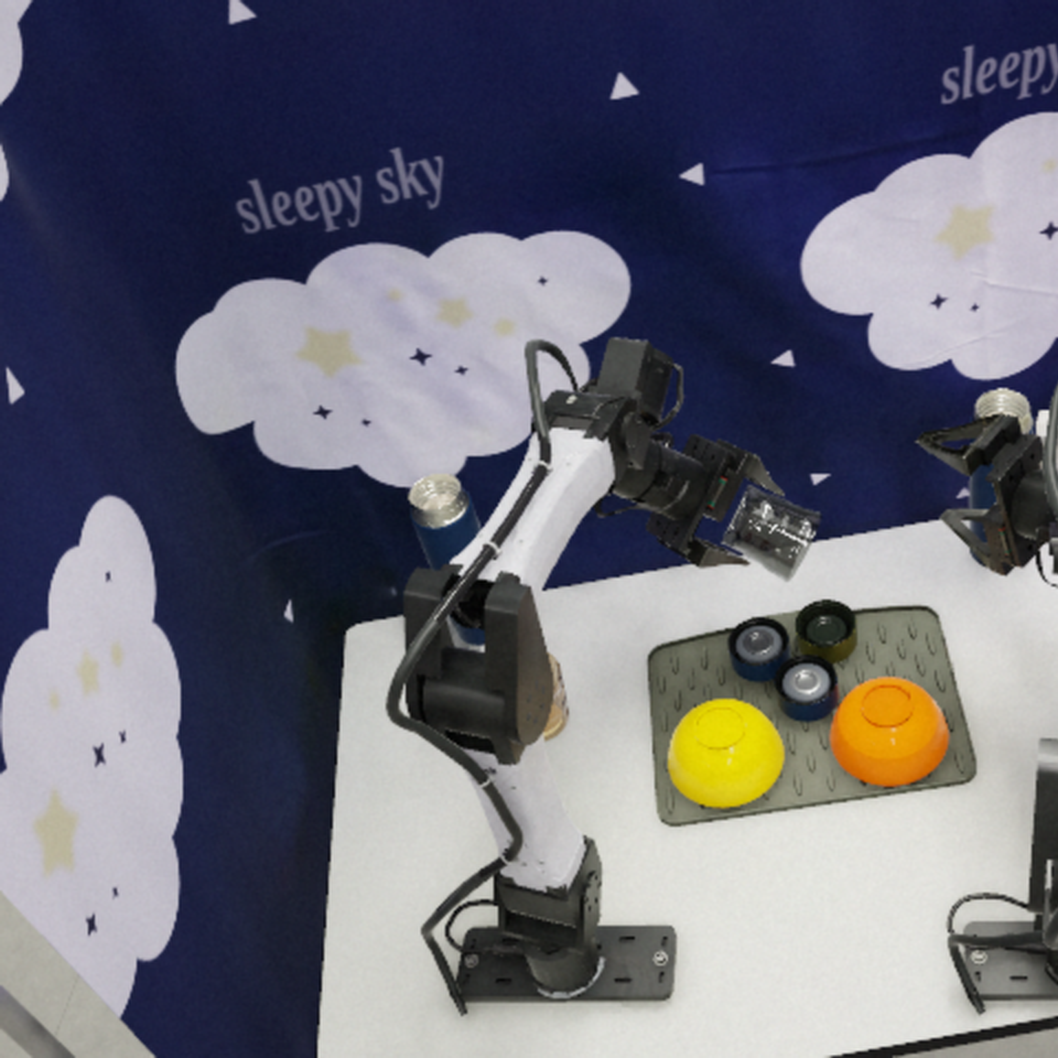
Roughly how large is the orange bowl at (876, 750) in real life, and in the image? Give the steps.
Real size ≈ 11.4 cm
Opposite edges: (831, 731), (947, 731)
Size in the image = 947 - 831 = 116 px
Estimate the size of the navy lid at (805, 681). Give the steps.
Real size ≈ 7.3 cm
Opposite edges: (802, 654), (811, 722)
Size in the image = √((811 - 802)² + (722 - 654)²) = 69 px
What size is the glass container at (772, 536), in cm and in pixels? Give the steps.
Real size ≈ 7.8 cm
Opposite edges: (733, 512), (808, 549)
Size in the image = √((808 - 733)² + (549 - 512)²) = 84 px
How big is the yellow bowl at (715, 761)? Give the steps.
Real size ≈ 11.5 cm
Opposite edges: (668, 752), (784, 752)
Size in the image = 784 - 668 = 116 px
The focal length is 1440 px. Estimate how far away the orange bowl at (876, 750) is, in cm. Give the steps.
Depth = focal length · real size / size in the image = 1440 · 11.4 / 116 = 141.5 cm
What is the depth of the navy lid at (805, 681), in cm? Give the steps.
Depth = focal length · real size / size in the image = 1440 · 7.3 / 69 = 152.3 cm
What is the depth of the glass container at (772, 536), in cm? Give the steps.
Depth = focal length · real size / size in the image = 1440 · 7.8 / 84 = 133.7 cm
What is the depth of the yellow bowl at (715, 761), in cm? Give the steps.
Depth = focal length · real size / size in the image = 1440 · 11.5 / 116 = 142.8 cm
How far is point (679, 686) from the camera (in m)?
1.54
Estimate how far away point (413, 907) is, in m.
1.39
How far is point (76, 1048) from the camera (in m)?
2.15
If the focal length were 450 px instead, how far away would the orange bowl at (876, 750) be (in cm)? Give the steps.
Depth = focal length · real size / size in the image = 450 · 11.4 / 116 = 44.2 cm
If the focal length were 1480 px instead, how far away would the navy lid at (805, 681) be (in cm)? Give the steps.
Depth = focal length · real size / size in the image = 1480 · 7.3 / 69 = 156.6 cm
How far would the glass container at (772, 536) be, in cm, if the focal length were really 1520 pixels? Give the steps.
Depth = focal length · real size / size in the image = 1520 · 7.8 / 84 = 141.1 cm
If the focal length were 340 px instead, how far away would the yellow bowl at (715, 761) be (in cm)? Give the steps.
Depth = focal length · real size / size in the image = 340 · 11.5 / 116 = 33.7 cm
